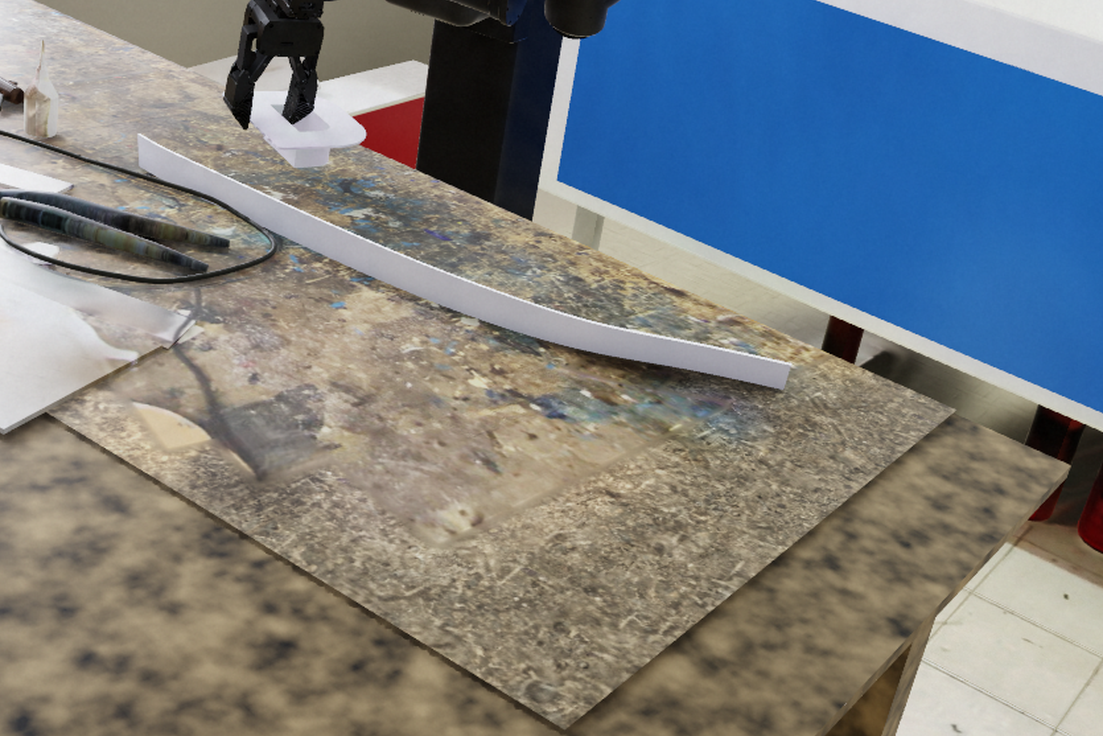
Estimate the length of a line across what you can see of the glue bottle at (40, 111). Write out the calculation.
Real size ≈ 7.8 cm
Edge pixels: (40, 75), (40, 137)
Apparent size = 137 − 75 = 62 px
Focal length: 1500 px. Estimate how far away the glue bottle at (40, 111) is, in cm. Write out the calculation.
Depth = focal length × real size / apparent size = 1500 × 7.8 / 62 = 188.7 cm
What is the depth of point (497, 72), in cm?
233.5
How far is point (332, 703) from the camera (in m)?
1.088
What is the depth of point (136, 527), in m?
1.227
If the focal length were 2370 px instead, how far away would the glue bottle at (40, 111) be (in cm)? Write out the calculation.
Depth = focal length × real size / apparent size = 2370 × 7.8 / 62 = 298.2 cm
